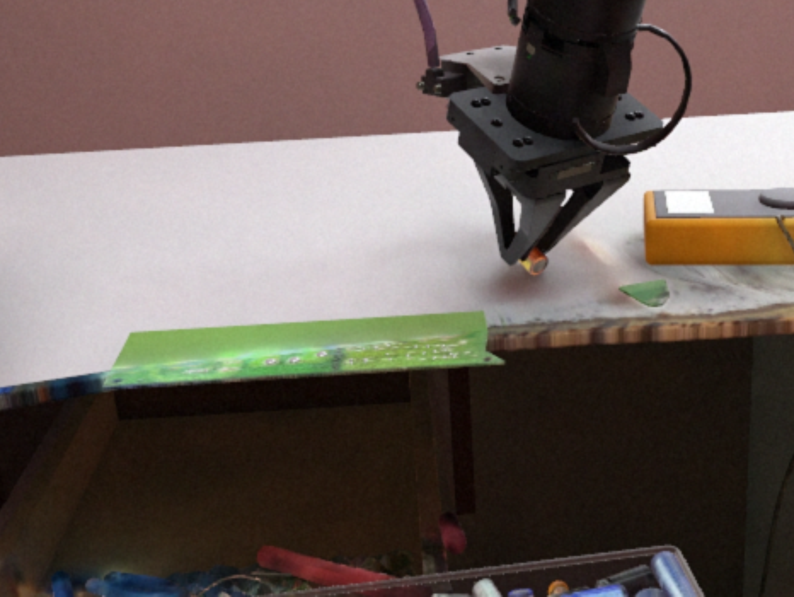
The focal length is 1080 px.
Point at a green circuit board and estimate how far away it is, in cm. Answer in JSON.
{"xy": [237, 343], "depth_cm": 53.9}
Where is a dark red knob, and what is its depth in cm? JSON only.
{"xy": [450, 521], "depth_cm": 62.4}
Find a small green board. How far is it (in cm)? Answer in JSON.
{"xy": [655, 292], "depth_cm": 58.8}
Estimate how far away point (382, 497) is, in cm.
77.1
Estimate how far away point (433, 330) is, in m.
0.548
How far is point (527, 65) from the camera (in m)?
0.538
